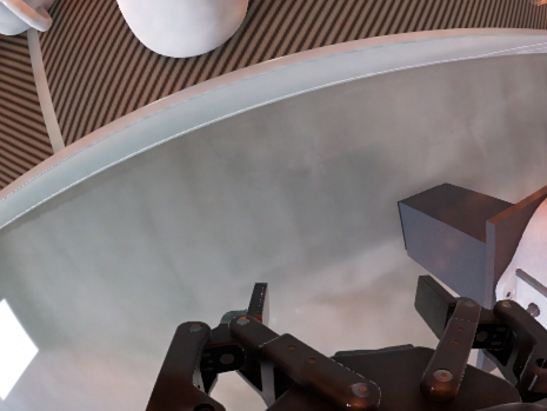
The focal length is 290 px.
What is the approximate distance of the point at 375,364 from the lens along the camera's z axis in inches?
3.18

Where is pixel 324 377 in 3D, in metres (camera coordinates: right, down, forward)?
(0.014, 0.047, 0.070)

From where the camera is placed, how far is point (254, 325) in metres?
0.105

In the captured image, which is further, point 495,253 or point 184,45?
point 495,253

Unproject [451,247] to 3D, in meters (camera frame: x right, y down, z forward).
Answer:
(0.251, 0.059, 0.355)

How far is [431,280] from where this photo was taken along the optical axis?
0.451 feet

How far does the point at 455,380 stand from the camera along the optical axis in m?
0.058

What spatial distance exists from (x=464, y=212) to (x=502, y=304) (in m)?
0.320

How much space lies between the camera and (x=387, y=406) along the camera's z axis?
2.43 inches

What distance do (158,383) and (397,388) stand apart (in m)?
0.071

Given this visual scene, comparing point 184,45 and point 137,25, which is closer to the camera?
point 137,25

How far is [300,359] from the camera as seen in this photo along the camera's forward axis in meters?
0.078

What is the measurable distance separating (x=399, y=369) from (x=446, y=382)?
0.019m

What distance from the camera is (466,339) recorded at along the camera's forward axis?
0.245ft

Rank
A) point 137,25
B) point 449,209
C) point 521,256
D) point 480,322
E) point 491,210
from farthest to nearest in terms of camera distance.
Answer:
1. point 449,209
2. point 491,210
3. point 521,256
4. point 137,25
5. point 480,322

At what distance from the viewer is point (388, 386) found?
0.228 feet

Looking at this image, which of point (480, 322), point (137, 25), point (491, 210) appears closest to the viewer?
point (480, 322)

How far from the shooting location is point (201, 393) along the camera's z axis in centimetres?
6.8

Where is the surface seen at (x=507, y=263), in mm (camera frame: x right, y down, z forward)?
(232, 56, 219)

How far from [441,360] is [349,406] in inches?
1.29

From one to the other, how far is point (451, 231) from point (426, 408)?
352 millimetres

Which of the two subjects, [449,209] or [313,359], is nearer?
[313,359]
